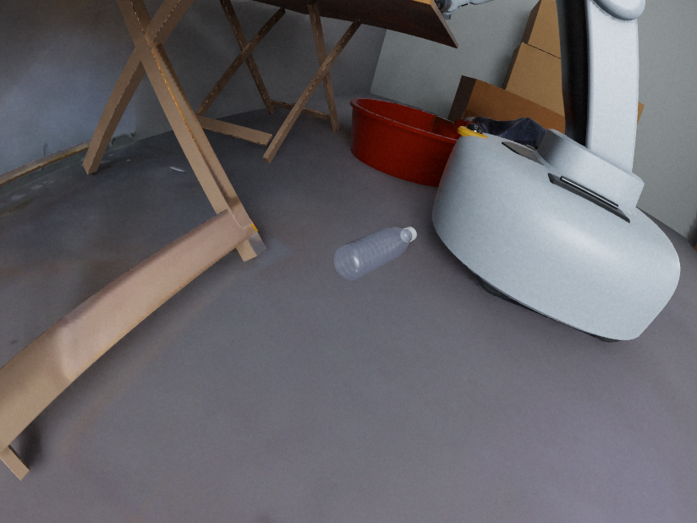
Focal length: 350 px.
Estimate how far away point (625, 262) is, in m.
0.466
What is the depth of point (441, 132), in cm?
139.8
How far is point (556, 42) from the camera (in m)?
1.810
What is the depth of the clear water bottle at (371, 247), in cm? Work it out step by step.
True size ≈ 6.2 cm
Edge pixels: (365, 235), (381, 267)
Apparent size = sqrt((381 - 365)^2 + (267 - 235)^2) = 36 px
Depth = focal length * true size / apparent size = 350 * 6.2 / 36 = 60.3 cm
